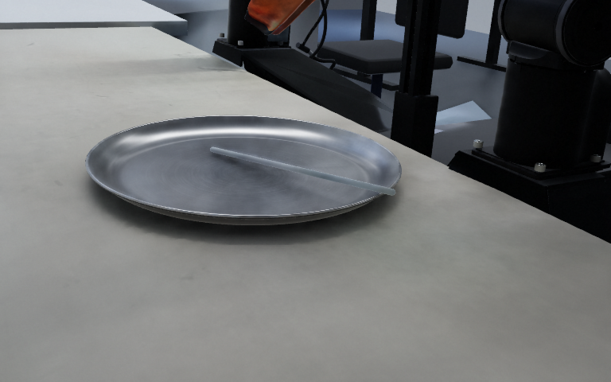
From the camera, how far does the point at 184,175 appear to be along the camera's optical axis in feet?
1.87

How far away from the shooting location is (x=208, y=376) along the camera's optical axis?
322 millimetres

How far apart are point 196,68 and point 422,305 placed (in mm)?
689

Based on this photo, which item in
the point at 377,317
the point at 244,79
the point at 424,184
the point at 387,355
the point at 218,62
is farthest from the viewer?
the point at 218,62

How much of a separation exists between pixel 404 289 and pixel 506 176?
21.0 cm

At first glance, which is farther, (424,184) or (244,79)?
(244,79)

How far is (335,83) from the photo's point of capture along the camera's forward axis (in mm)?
1064

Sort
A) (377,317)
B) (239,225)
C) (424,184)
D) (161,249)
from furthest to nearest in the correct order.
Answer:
(424,184)
(239,225)
(161,249)
(377,317)

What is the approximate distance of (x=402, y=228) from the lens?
49.6cm

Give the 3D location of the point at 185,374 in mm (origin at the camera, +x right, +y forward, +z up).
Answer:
(-57, 323, -87)

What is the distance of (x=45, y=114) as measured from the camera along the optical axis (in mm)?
726

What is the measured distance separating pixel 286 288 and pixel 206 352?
0.08 metres

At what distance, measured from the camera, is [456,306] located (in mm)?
395

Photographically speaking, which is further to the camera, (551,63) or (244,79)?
(244,79)

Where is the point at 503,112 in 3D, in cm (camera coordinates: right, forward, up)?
(16.9, 58.3, 6.7)

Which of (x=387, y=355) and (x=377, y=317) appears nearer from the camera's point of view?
(x=387, y=355)

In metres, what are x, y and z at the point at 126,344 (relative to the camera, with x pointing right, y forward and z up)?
(-0.090, 0.342, -0.077)

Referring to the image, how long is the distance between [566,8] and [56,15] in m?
1.11

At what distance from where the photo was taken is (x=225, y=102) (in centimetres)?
81.6

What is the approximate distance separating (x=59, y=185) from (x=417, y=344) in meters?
0.32

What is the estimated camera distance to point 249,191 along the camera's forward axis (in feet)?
1.78

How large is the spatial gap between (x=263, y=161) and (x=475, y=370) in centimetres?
29.4

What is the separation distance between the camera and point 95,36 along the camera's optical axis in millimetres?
1212
